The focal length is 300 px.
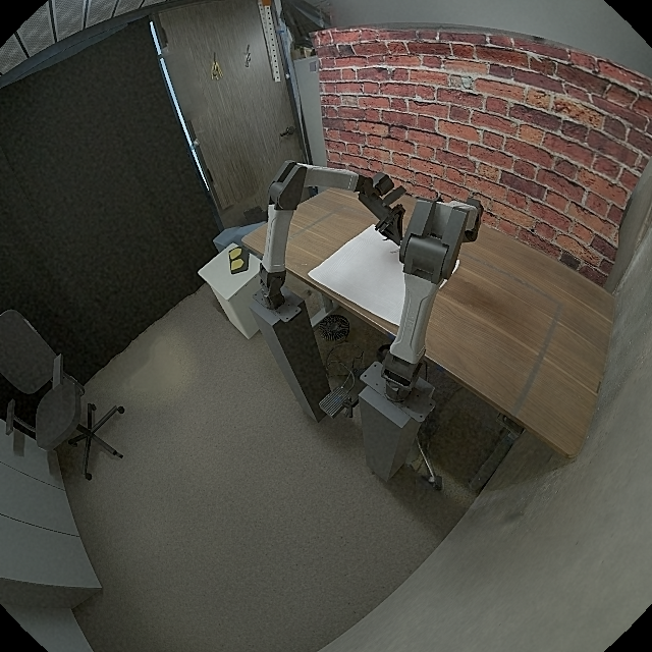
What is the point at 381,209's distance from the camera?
86.3 cm

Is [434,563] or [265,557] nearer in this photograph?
[434,563]

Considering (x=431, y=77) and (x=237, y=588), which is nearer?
(x=431, y=77)

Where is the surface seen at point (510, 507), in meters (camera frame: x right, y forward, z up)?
(0.592, 0.688, -0.582)

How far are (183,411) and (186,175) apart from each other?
1716 mm

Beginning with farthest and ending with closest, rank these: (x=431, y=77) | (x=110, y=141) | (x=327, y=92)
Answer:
(x=110, y=141) → (x=327, y=92) → (x=431, y=77)

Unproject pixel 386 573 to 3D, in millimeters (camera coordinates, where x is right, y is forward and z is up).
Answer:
(283, 1020, -1155)

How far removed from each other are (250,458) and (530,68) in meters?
2.160

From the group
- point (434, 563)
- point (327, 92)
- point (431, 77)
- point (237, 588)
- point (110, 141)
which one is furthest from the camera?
point (110, 141)

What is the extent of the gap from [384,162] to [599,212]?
3.315ft

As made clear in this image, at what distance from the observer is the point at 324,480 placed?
1.372m

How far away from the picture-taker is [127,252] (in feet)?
6.004

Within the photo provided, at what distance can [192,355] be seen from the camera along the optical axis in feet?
6.660

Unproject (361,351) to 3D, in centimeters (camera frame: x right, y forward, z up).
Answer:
(22.0, 183.0, -16.2)

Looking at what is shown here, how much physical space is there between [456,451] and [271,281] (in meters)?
1.257

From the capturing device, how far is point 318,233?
1207mm

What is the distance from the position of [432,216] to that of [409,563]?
4.718ft

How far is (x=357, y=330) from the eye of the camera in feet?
6.405

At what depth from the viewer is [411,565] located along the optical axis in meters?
1.022

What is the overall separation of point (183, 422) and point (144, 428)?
34.4 centimetres

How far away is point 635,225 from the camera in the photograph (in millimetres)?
742

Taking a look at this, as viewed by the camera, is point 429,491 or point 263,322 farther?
point 429,491

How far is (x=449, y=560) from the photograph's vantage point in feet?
2.531
